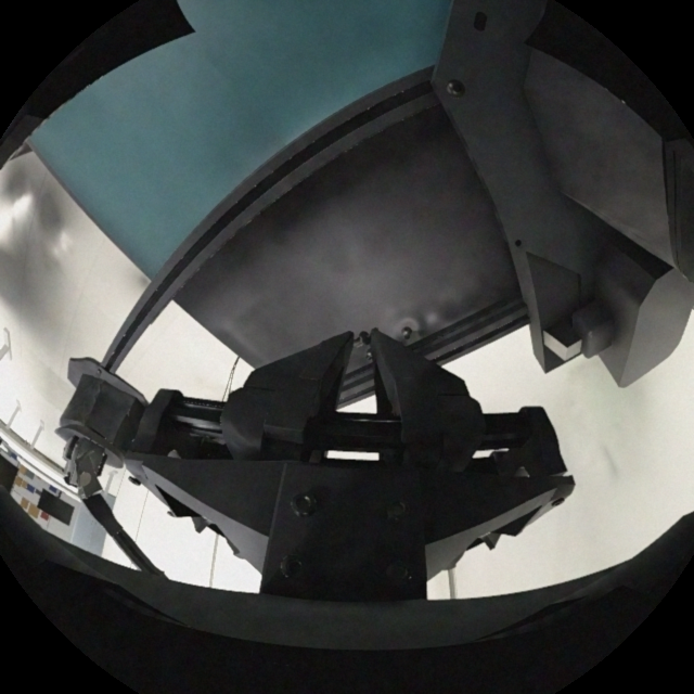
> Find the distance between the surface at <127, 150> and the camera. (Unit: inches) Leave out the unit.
4.1
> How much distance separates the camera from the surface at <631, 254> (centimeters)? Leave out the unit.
9.4
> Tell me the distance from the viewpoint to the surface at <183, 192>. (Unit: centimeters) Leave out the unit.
13.1
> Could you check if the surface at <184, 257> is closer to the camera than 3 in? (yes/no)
No
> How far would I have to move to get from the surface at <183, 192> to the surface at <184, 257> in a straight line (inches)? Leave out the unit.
1.7
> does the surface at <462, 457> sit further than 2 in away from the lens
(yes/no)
Yes
